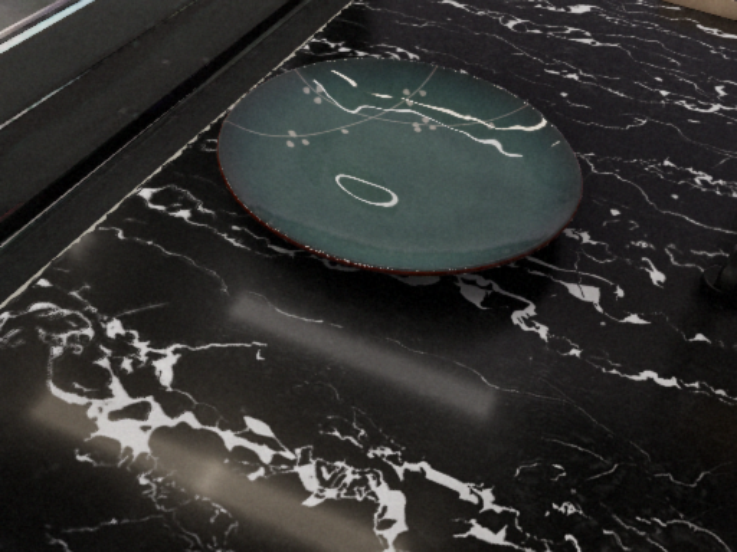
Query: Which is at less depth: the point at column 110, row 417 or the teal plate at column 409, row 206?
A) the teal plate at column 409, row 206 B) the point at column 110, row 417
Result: B)
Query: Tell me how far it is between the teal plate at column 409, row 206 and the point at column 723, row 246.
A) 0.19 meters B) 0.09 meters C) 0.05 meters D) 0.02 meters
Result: A)
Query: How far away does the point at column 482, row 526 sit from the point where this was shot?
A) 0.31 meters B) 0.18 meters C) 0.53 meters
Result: A)
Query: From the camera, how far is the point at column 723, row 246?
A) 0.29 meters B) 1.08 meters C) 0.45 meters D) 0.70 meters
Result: C)
